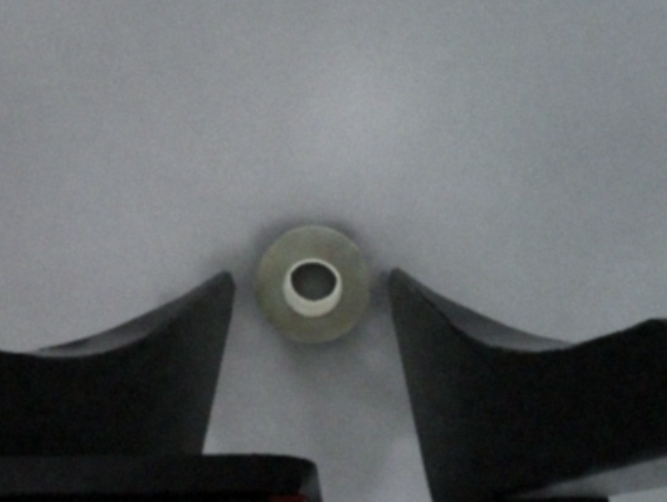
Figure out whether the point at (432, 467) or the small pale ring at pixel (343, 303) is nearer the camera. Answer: the point at (432, 467)
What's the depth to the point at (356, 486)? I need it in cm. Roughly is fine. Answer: 19 cm
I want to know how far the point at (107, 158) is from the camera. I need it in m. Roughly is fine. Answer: 0.16 m
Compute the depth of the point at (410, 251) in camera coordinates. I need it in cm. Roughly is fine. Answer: 17 cm
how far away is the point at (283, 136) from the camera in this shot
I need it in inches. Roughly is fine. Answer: 6 in
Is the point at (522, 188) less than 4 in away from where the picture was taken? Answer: nope
